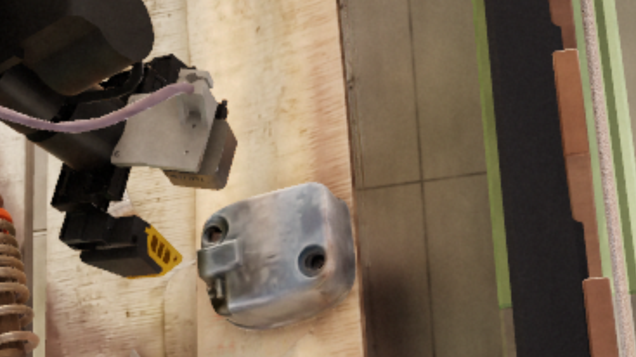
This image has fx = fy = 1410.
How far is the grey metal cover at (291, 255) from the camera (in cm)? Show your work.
Real size ≈ 11.9 cm
Edge pixels: (201, 278), (353, 240)
Apparent size = √((353 − 201)² + (278 − 240)²) = 157 px
Distance = focal length × real size ÷ apparent size = 1410 × 11.9 ÷ 157 = 106.9 cm
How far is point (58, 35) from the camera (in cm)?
84.4
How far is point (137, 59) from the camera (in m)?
0.86
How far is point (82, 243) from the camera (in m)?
0.99
